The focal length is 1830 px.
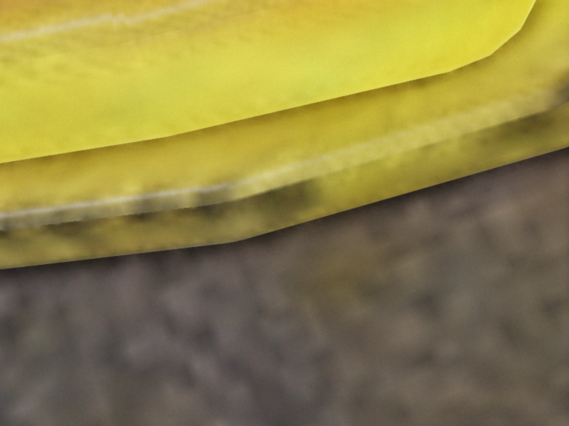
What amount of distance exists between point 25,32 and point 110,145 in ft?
0.15

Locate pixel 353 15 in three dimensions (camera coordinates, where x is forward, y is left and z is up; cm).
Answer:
(44.4, -1.7, 4.8)

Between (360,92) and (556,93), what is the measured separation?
0.164ft

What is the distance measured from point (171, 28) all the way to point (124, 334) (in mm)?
88

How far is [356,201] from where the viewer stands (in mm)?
481

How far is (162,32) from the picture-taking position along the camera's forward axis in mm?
443

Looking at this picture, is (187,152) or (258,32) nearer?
(258,32)

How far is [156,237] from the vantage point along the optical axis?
1.587 ft

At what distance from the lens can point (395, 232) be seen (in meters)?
0.48

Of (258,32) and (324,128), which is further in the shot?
(324,128)

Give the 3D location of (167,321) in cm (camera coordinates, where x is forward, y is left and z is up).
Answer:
(48.3, 3.1, -2.9)

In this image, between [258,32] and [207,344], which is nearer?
[258,32]

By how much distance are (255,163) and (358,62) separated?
3.9cm

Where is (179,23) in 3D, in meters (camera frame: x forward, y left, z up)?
(0.443, 0.025, 0.046)

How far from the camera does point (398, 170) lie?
47.4 cm

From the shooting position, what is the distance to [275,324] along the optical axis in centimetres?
47.5

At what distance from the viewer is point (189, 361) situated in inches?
18.68

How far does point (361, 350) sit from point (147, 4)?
0.338 feet

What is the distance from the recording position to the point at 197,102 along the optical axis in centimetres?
46.5

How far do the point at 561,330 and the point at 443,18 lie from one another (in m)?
0.08

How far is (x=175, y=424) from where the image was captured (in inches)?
18.31
